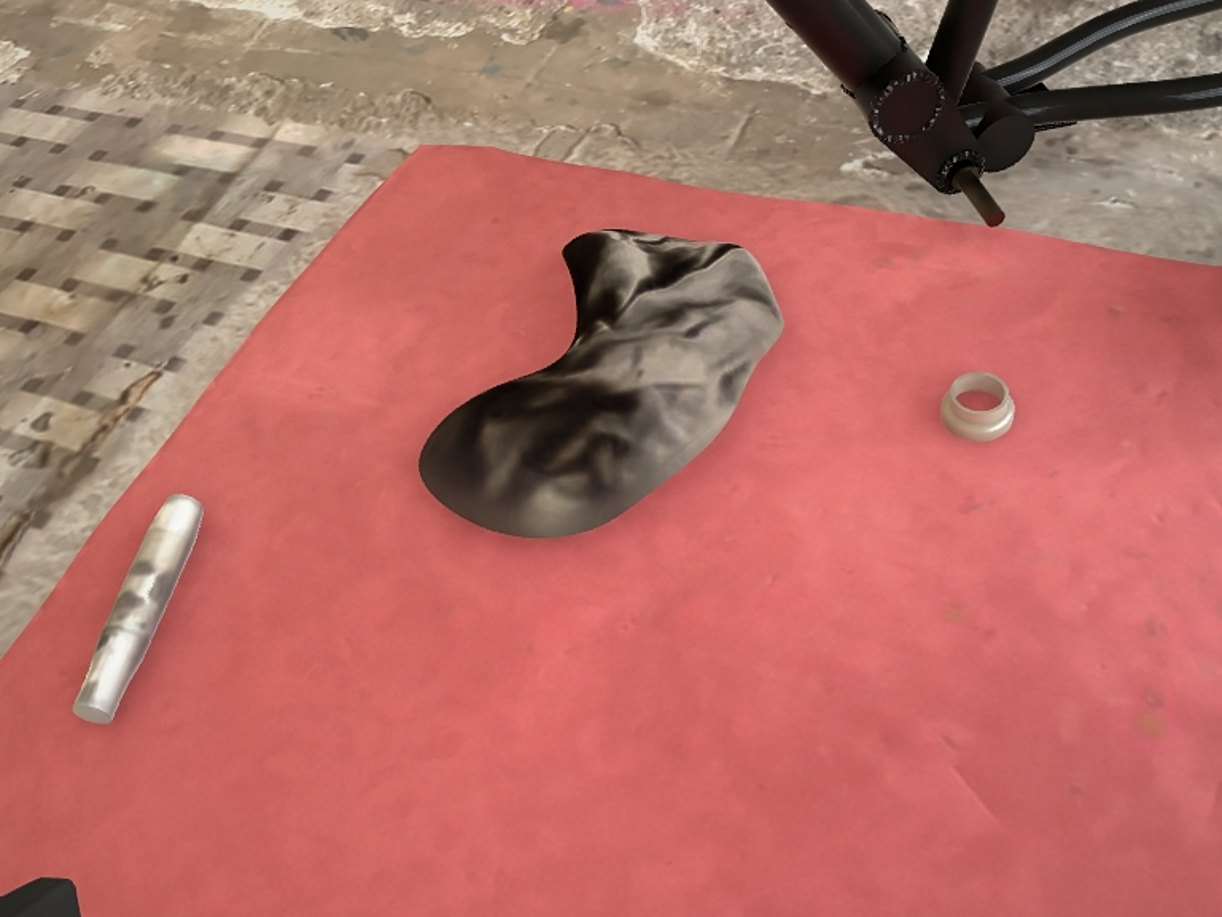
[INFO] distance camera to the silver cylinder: 61 centimetres
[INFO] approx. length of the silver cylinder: 13 centimetres
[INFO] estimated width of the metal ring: 4 centimetres
